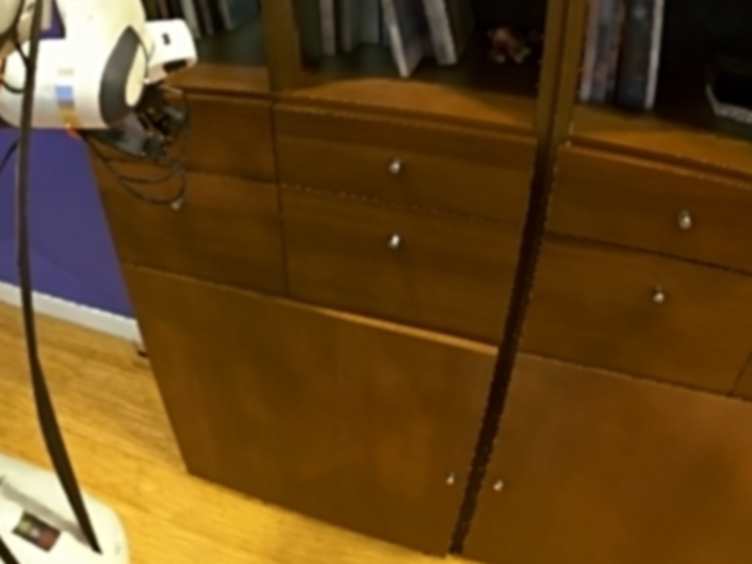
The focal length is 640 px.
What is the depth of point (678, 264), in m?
0.736
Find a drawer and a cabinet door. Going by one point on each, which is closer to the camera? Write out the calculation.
Drawer: pixel (368, 244), depth ≈ 92.2 cm
Cabinet door: pixel (386, 452), depth ≈ 121.0 cm
Depths: 92.2 < 121.0
Closer: drawer
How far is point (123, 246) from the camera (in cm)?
114.0
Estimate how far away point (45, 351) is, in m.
2.048
